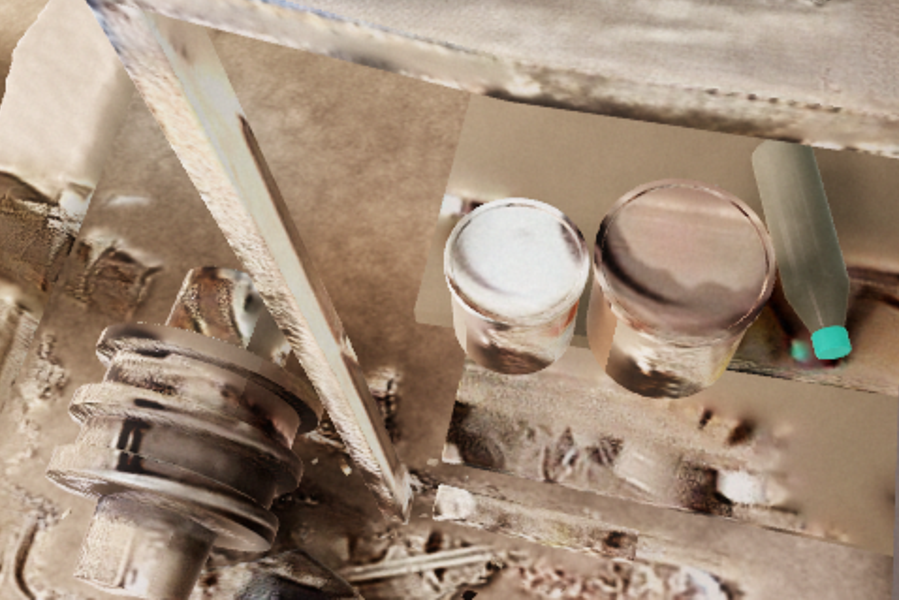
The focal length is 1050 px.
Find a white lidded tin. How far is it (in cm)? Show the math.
Pixel: (521, 245)
Endpoints: (451, 297), (588, 274)
Size in the image = sqrt((588 - 451)^2 + (297 - 274)^2) = 139 px
True size ≈ 8.1 cm
Distance from the camera = focal length * true size / size in the image = 1050 * 8.1 / 139 = 61.2 cm
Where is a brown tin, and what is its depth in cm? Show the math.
Pixel: (700, 251)
Endpoints: (671, 398), (692, 178)
Size in the image = sqrt((692 - 671)^2 + (398 - 178)^2) = 221 px
True size ≈ 13.9 cm
Distance from the camera = focal length * true size / size in the image = 1050 * 13.9 / 221 = 66.0 cm
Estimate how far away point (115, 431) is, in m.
1.013
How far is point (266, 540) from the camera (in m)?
1.048
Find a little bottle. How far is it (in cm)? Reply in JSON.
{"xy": [790, 185], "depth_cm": 69.5}
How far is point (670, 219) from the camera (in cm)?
62.2
